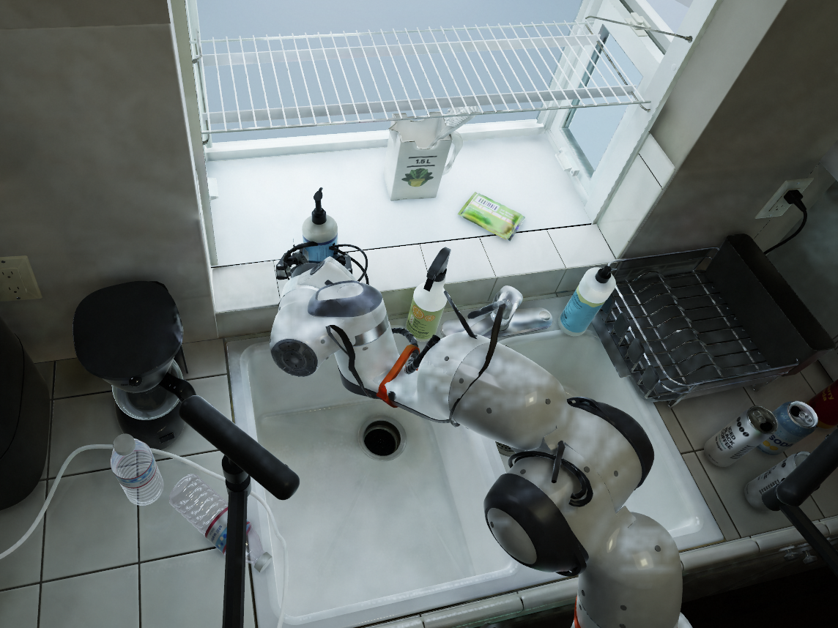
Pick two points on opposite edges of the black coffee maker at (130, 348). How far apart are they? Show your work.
Actual size ≈ 18.3 cm
Opposite edges: (116, 284), (140, 392)
Size in the image = √((140 - 116)² + (392 - 284)²) = 111 px
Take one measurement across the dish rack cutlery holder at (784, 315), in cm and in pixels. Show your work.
Actual size ≈ 29.2 cm
Opposite edges: (720, 250), (810, 364)
Size in the image = √((810 - 720)² + (364 - 250)²) = 145 px
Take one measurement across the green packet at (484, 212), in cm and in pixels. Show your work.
Actual size ≈ 13.1 cm
Opposite edges: (465, 202), (517, 229)
Size in the image = √((517 - 465)² + (229 - 202)²) = 59 px
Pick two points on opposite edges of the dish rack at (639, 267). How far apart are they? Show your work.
Actual size ≈ 31.6 cm
Opposite edges: (655, 254), (727, 390)
Size in the image = √((727 - 655)² + (390 - 254)²) = 154 px
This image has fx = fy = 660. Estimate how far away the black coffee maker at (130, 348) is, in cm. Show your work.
Distance = focal length × actual size / size in the image = 660 × 18.3 / 111 = 108.8 cm
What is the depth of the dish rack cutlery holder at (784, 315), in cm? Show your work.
Distance = focal length × actual size / size in the image = 660 × 29.2 / 145 = 132.9 cm
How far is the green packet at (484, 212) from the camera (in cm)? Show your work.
Distance = focal length × actual size / size in the image = 660 × 13.1 / 59 = 146.5 cm
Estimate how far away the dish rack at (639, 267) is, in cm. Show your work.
Distance = focal length × actual size / size in the image = 660 × 31.6 / 154 = 135.4 cm
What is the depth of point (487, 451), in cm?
123.2
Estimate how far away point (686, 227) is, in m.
1.386
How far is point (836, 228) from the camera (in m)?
1.352
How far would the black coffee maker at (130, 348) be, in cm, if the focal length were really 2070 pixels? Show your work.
Distance = focal length × actual size / size in the image = 2070 × 18.3 / 111 = 341.3 cm
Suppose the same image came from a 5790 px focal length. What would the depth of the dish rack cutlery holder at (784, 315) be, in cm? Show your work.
Distance = focal length × actual size / size in the image = 5790 × 29.2 / 145 = 1166.0 cm
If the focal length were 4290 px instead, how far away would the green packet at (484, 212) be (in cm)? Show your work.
Distance = focal length × actual size / size in the image = 4290 × 13.1 / 59 = 952.5 cm
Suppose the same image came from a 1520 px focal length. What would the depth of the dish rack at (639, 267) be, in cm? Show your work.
Distance = focal length × actual size / size in the image = 1520 × 31.6 / 154 = 311.9 cm
